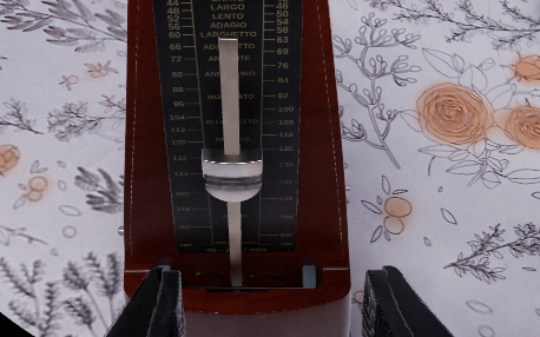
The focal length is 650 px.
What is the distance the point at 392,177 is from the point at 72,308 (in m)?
0.164

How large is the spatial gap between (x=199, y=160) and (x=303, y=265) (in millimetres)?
70

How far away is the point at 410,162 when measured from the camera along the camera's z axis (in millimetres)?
331

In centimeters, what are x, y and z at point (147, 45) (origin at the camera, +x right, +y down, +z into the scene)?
(-2.9, -2.9, 15.4)

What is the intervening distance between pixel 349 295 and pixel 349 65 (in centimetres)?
16.5

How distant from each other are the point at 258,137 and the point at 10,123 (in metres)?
0.207

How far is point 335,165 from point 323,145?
0.011 metres

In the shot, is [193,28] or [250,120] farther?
[250,120]

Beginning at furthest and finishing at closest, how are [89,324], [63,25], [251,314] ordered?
[63,25] > [89,324] > [251,314]

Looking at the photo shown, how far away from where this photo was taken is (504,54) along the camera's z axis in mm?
367

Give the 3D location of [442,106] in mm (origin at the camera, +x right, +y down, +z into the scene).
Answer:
(91, -33, 349)

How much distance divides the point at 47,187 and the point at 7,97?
62mm

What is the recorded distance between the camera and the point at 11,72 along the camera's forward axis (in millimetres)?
353

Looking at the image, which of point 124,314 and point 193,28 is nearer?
point 124,314

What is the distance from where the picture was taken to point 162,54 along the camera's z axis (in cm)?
15.4

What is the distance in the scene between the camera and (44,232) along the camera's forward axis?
30.7 cm

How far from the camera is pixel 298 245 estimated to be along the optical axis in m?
0.226

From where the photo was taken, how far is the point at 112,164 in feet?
1.070

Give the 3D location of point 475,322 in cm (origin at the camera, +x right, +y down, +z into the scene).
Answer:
(9.1, 6.8, 29.1)

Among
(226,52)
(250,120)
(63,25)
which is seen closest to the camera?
(226,52)

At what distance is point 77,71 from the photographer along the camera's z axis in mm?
355

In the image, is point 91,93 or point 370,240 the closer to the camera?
point 370,240

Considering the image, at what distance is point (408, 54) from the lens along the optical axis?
366 millimetres
